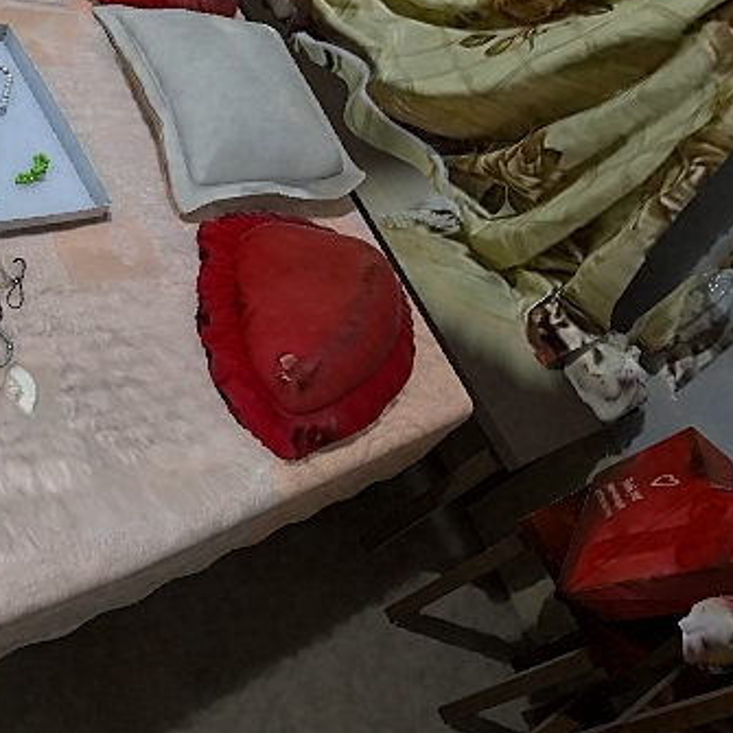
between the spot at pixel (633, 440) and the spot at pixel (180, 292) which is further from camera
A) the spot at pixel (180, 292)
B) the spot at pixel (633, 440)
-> B) the spot at pixel (633, 440)
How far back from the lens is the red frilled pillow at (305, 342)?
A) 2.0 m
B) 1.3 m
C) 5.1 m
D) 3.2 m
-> B) 1.3 m
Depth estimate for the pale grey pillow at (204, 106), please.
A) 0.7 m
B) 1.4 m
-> B) 1.4 m
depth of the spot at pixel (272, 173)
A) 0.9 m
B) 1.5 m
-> B) 1.5 m
